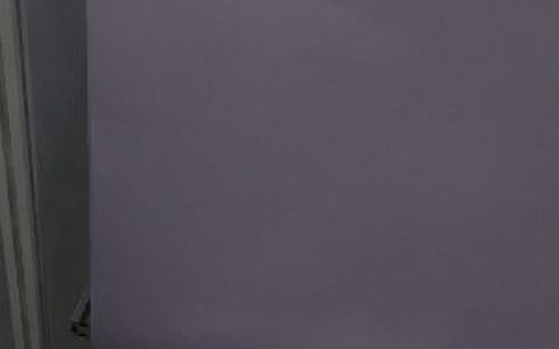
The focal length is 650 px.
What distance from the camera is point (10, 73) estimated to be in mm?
521

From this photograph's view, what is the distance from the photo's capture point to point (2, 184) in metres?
0.593

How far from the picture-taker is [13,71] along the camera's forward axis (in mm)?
520

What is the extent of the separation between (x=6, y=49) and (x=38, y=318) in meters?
0.326

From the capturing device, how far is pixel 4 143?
22.62 inches

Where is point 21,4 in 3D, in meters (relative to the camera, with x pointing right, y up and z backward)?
(-0.211, 0.139, -0.506)

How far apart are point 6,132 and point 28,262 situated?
0.497 ft

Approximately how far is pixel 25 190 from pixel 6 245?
0.263ft

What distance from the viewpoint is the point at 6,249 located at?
643 millimetres

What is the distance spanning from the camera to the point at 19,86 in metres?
0.534

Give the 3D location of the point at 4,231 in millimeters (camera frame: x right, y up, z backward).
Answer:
(-271, -56, -628)

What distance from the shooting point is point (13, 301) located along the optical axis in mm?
688

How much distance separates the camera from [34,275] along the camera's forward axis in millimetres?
664

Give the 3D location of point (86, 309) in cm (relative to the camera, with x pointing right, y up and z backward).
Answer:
(-24.5, -17.0, -82.3)

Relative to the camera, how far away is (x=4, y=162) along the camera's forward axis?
579 millimetres
